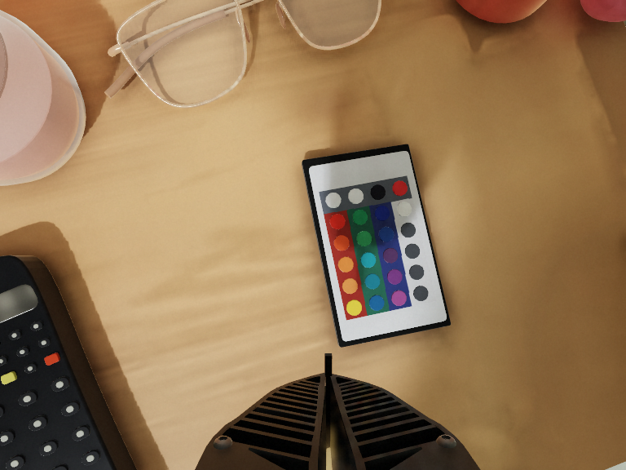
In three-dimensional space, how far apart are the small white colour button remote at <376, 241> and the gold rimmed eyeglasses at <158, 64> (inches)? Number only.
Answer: 5.2
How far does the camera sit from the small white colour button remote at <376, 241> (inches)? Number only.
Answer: 7.7
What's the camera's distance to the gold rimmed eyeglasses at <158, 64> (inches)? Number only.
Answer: 7.3
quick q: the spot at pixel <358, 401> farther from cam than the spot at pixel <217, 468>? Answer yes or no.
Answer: yes
